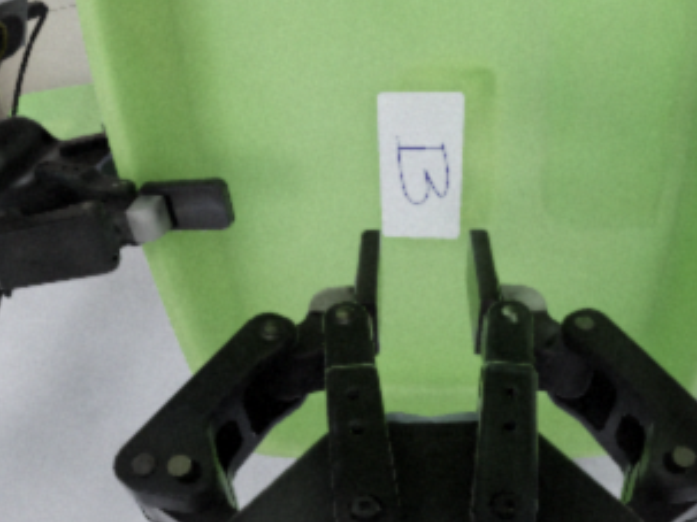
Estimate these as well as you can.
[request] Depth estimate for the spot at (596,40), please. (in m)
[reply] 0.200 m
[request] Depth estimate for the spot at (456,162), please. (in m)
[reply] 0.242 m
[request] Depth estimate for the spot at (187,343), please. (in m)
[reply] 0.277 m
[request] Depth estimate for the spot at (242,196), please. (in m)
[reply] 0.273 m
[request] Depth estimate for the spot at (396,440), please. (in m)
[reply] 0.112 m
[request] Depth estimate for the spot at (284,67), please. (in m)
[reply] 0.230 m
